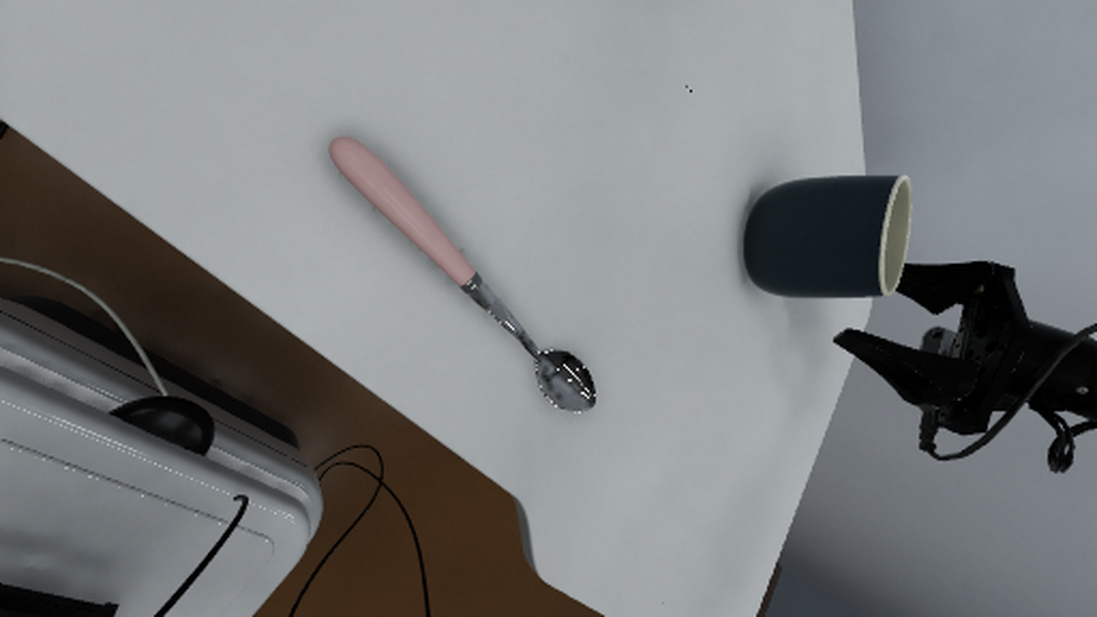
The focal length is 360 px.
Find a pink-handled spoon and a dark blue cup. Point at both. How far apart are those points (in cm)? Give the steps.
Pink-handled spoon: pixel (363, 172), depth ~ 11.0 cm
Dark blue cup: pixel (860, 258), depth ~ 22.8 cm
Offset in the image plane ~ 25.6 cm
Depth offset = 22.8 - 11.0 = 11.8 cm
Total distance = sqrt(offset in the image plane**2 + depth offset**2) = sqrt(25.6**2 + 11.8**2) = 28.2 cm
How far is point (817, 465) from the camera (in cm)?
131.1
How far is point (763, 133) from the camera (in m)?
0.291
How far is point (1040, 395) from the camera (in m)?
0.250
